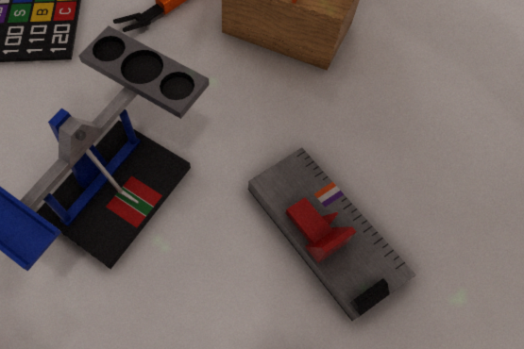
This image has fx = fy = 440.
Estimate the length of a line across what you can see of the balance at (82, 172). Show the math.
Actual span ≈ 15.9 cm
Edge pixels: (13, 260), (173, 60)
Span in the image = √((173 - 13)² + (260 - 60)²) = 256 px
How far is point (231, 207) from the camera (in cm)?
31.9
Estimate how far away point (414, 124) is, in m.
0.34
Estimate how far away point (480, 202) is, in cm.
30.9
